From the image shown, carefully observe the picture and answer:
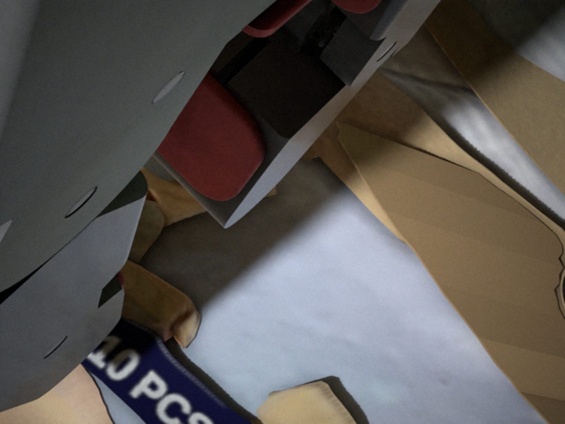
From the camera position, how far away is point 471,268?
0.435 m

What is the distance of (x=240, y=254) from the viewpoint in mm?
471

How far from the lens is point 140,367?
1.448 feet

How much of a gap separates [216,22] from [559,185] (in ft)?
0.960

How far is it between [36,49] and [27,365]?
16.9cm

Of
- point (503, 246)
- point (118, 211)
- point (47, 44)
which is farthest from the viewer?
point (503, 246)

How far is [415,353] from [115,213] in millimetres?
206

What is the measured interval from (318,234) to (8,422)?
9.6 cm

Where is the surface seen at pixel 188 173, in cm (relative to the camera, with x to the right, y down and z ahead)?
(-2.0, -0.8, 39.4)

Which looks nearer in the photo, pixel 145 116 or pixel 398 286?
pixel 145 116

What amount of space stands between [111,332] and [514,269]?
100mm

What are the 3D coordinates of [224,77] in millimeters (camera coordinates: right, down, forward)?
(-12, -28, 383)

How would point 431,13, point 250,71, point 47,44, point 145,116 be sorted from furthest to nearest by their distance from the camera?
point 431,13
point 250,71
point 145,116
point 47,44

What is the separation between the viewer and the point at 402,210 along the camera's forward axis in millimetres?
436

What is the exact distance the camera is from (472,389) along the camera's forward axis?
456 millimetres

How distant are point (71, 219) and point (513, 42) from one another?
294 millimetres

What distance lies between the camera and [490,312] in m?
0.427

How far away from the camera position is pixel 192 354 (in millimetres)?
453

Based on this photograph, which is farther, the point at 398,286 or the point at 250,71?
the point at 398,286

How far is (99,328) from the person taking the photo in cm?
37.1

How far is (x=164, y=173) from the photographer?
482mm

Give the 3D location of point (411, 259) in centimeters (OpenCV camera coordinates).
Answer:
(3.3, 1.2, 47.1)

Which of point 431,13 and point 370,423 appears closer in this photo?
point 370,423
